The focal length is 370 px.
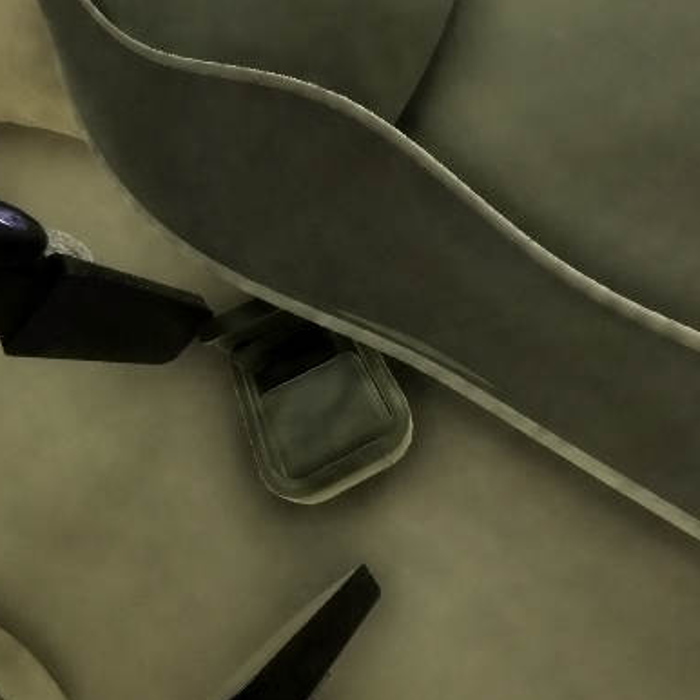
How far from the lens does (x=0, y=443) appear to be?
0.404 feet

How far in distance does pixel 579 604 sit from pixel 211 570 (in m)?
0.091

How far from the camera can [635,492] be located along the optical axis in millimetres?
70

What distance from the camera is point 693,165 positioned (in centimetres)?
6.5

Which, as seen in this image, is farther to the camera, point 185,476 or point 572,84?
point 185,476

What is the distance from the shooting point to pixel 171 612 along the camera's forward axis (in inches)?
3.92

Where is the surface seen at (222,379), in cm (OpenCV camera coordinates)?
(-4.0, 0.9, 12.0)

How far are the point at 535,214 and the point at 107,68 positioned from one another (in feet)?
0.347

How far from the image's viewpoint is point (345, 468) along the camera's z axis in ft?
0.280

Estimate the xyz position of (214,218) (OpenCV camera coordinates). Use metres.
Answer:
(-0.033, -0.033, 0.093)

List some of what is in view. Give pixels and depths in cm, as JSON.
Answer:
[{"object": "small rectangular holder", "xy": [320, 383], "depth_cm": 9.6}]

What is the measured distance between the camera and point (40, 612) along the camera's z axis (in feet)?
0.341

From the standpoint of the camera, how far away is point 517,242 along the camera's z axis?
0.068 metres

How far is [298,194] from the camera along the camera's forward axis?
8.3 cm

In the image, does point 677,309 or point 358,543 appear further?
point 358,543

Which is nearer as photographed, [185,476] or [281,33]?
[281,33]

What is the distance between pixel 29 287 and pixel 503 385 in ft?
0.302
